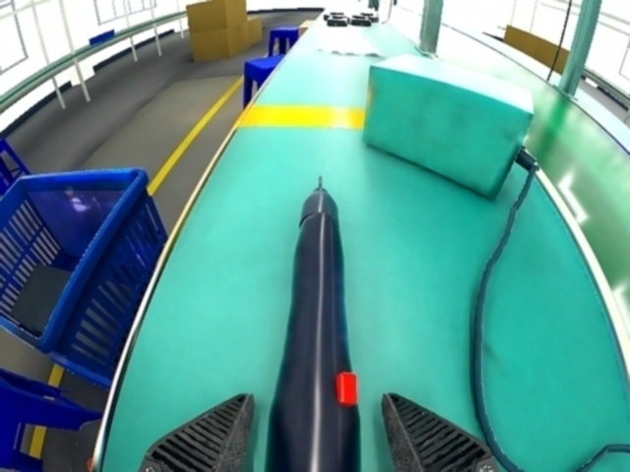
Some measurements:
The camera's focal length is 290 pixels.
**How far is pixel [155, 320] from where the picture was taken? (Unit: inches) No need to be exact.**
around 6in

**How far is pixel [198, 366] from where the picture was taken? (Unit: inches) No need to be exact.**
around 6in

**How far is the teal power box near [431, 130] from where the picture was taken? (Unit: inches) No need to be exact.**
around 9in

